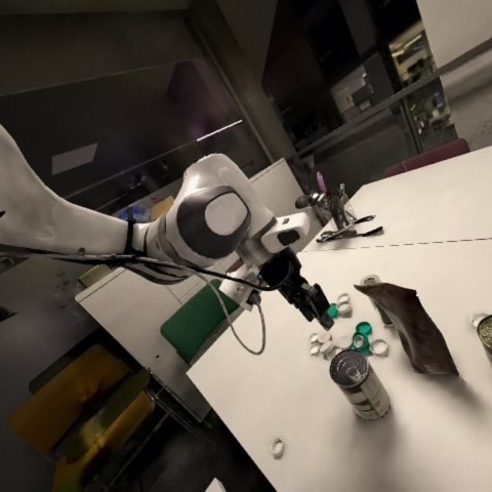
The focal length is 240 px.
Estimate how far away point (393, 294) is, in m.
0.407
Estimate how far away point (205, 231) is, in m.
0.269
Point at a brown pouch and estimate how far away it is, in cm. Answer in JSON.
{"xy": [398, 300], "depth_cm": 39.9}
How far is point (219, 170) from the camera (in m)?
0.331
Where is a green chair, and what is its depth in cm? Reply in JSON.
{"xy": [182, 336], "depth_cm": 140.5}
